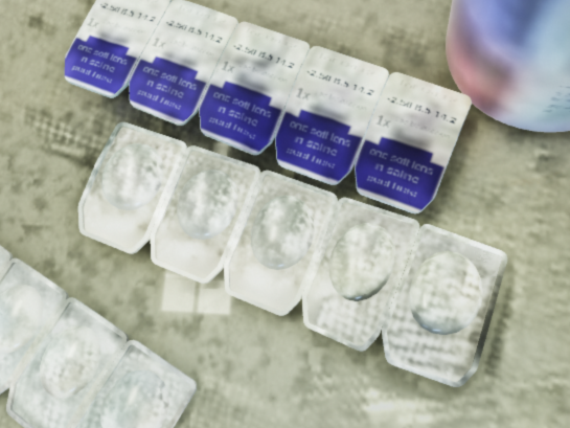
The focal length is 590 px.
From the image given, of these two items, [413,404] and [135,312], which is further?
[135,312]

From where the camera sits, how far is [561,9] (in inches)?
5.59

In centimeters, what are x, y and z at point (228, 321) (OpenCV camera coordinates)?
(-2.0, 3.8, 20.9)

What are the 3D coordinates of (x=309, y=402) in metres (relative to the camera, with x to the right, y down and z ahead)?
(0.007, 0.062, 0.199)

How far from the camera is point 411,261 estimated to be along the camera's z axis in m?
0.202

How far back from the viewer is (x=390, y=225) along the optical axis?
0.682 feet

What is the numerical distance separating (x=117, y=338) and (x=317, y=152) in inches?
3.83

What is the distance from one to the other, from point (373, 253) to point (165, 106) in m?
0.090

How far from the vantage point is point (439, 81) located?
219 mm

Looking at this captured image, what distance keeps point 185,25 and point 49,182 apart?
0.083 m

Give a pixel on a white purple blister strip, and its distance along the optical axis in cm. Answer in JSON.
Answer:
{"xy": [231, 92], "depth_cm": 20.8}

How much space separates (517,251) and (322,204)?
66 millimetres

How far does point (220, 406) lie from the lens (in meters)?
0.203

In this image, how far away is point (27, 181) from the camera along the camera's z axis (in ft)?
0.771

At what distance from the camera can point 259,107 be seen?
0.679ft

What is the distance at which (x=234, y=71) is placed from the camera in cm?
20.9
